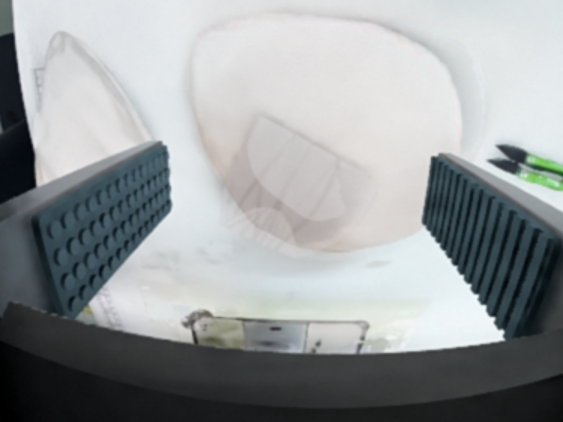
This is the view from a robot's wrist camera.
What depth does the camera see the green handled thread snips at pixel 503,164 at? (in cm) 23.2 cm
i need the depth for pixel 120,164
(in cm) 7.7 cm
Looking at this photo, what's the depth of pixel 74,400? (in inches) 0.7 in
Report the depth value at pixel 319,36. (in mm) 184 mm
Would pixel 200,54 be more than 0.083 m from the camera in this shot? Yes
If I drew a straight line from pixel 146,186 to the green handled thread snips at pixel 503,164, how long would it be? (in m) 0.257 m
